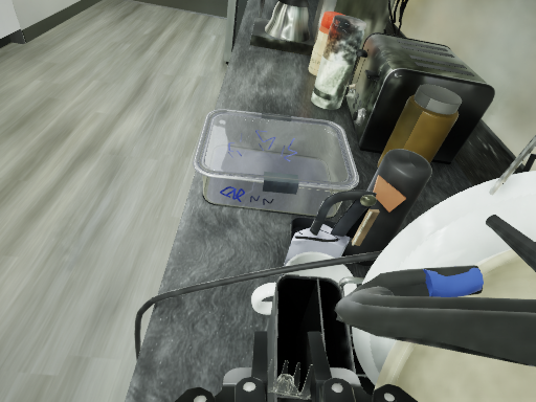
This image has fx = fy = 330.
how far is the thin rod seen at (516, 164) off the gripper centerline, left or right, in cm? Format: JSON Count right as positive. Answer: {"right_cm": 13.3}
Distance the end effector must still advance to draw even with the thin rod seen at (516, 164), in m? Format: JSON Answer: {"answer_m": 0.032}
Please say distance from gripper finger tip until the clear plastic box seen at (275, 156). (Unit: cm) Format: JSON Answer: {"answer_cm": 41.1}
